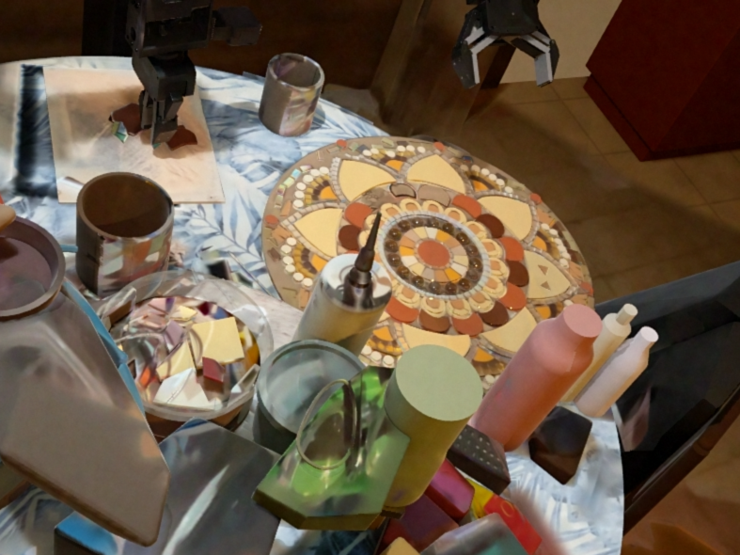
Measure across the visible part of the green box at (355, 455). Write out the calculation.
Real span ≈ 10.2 cm
Opposite edges: (302, 420), (393, 480)
Apparent span = sqrt((393 - 302)^2 + (480 - 420)^2) = 109 px
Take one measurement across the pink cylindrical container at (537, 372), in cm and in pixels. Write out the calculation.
Real span ≈ 7.2 cm
Opposite edges: (514, 354), (565, 393)
Apparent span = sqrt((565 - 514)^2 + (393 - 354)^2) = 64 px
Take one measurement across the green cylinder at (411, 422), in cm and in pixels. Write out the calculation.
Real span ≈ 7.9 cm
Opposite edges: (383, 404), (449, 447)
Apparent span = sqrt((449 - 383)^2 + (447 - 404)^2) = 79 px
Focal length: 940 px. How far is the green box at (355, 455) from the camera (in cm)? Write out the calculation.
Depth = focal length * real span / apparent span = 940 * 10.2 / 109 = 88.0 cm
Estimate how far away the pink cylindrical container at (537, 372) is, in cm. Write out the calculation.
Depth = focal length * real span / apparent span = 940 * 7.2 / 64 = 105.8 cm
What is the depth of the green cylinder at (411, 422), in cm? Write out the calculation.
Depth = focal length * real span / apparent span = 940 * 7.9 / 79 = 94.0 cm
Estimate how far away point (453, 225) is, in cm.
138.2
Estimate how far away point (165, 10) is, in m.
1.128
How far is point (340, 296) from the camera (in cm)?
97.4
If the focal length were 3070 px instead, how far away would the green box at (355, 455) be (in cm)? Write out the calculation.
Depth = focal length * real span / apparent span = 3070 * 10.2 / 109 = 287.3 cm
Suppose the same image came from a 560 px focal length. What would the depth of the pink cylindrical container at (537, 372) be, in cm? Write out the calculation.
Depth = focal length * real span / apparent span = 560 * 7.2 / 64 = 63.0 cm
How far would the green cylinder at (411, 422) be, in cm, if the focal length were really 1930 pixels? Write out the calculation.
Depth = focal length * real span / apparent span = 1930 * 7.9 / 79 = 193.0 cm
